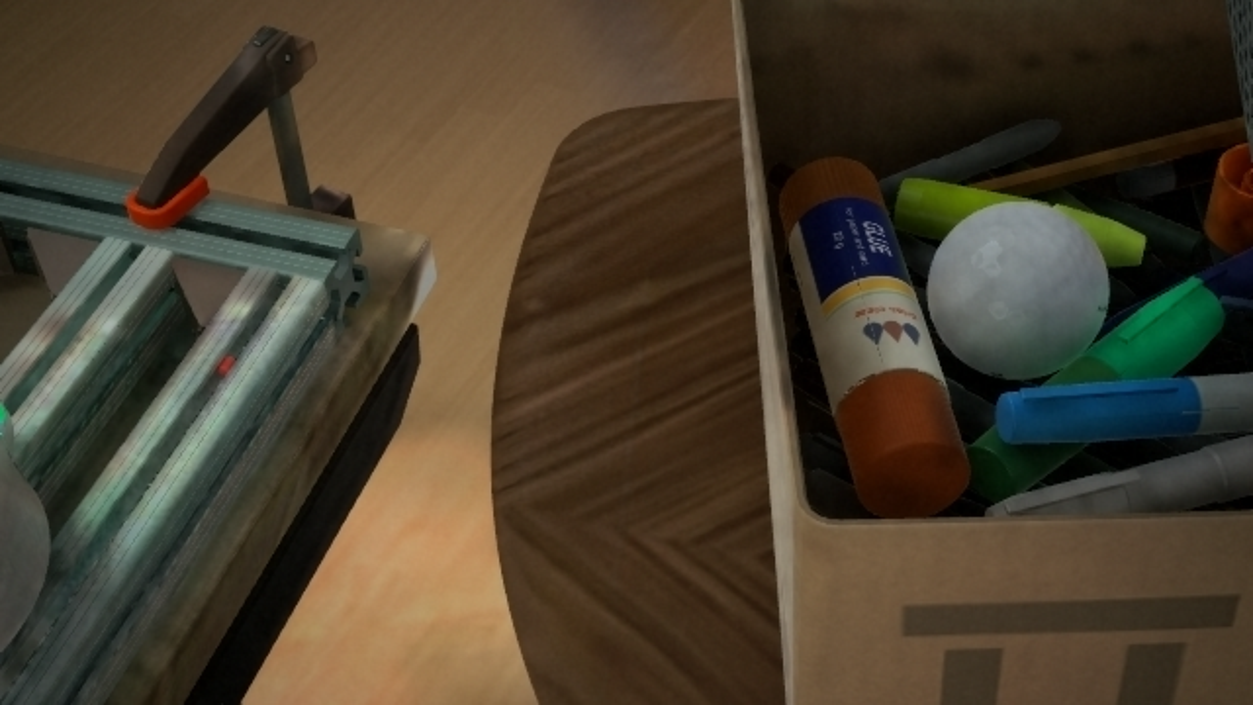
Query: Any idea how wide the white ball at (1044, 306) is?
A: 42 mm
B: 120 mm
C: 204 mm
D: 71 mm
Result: A
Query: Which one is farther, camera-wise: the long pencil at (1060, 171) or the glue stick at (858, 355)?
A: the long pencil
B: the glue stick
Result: A
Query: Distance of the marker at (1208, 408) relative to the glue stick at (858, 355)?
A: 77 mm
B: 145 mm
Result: A
